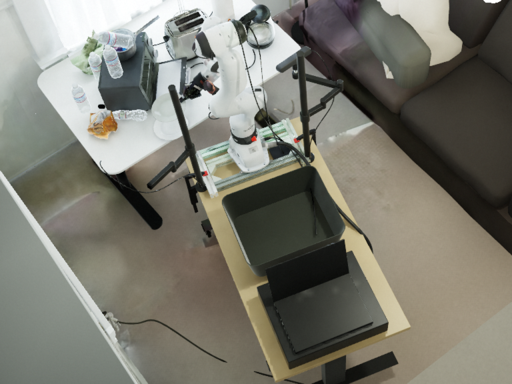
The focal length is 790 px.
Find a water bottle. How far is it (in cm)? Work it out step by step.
Position in the image: (123, 39)
Edges: (98, 36), (132, 42)
Size in pixels = √((132 - 98)² + (42 - 36)²) = 35 px
Actual size ≈ 17.2 cm
Depth = focal length · actual size / size in pixels = 790 · 17.2 / 35 = 388.2 cm
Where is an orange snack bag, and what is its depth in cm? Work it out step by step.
Position in the image: (101, 121)
Edges: (100, 138), (106, 110)
Size in pixels = √((106 - 100)² + (138 - 110)²) = 29 px
Actual size ≈ 14.0 cm
Depth = focal length · actual size / size in pixels = 790 · 14.0 / 29 = 381.4 cm
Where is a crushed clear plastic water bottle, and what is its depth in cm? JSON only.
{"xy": [129, 115], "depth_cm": 386.7}
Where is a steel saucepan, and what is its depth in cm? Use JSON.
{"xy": [129, 52], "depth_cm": 379.9}
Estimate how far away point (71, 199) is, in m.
4.582
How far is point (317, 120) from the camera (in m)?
4.723
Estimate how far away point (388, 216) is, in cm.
434.7
